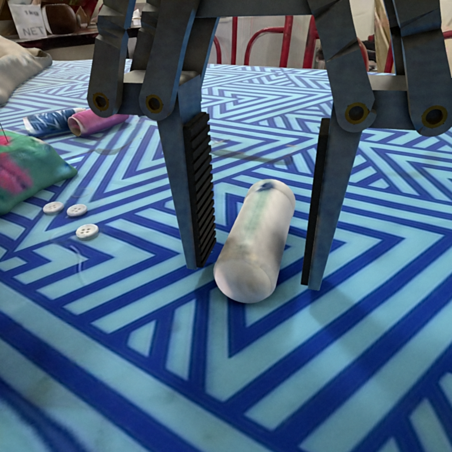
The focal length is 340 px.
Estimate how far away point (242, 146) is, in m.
0.298
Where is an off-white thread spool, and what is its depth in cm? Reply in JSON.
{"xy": [248, 279], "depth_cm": 13.5}
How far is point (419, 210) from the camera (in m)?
0.203
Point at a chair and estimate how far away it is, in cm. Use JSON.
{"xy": [286, 31], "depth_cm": 103.6}
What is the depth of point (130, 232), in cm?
19.4
